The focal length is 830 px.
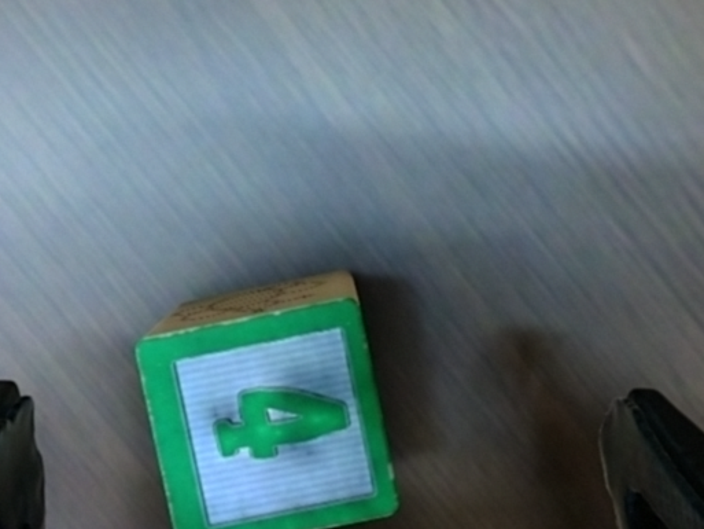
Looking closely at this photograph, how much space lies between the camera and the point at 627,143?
0.136 m

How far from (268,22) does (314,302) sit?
0.051 meters

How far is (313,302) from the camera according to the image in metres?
0.107

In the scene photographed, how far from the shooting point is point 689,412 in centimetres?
14.1

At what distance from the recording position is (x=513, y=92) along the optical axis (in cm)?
13.5

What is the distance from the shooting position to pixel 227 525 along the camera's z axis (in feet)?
0.360

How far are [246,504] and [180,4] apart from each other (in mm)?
78

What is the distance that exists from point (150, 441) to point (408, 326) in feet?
0.154

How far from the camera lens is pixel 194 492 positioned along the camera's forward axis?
109 millimetres

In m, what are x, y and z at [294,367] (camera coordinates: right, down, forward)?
(-0.008, 0.013, 0.108)

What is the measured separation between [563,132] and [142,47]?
70mm

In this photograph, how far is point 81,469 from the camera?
139 millimetres

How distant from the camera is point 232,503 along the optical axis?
0.110 metres

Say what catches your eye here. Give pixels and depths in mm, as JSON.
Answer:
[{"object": "wooden toy block", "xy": [273, 437], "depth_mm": 108}]

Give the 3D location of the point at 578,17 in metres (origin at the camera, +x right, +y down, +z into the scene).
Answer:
(0.037, -0.040, 0.134)
